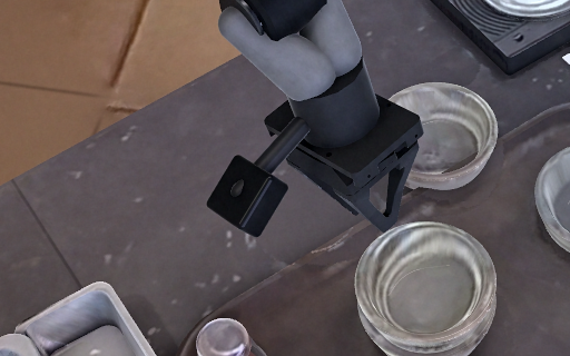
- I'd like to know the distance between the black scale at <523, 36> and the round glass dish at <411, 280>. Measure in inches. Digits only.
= 10.8
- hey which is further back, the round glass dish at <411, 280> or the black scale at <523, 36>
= black scale
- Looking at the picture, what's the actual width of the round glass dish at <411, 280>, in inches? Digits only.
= 4.2
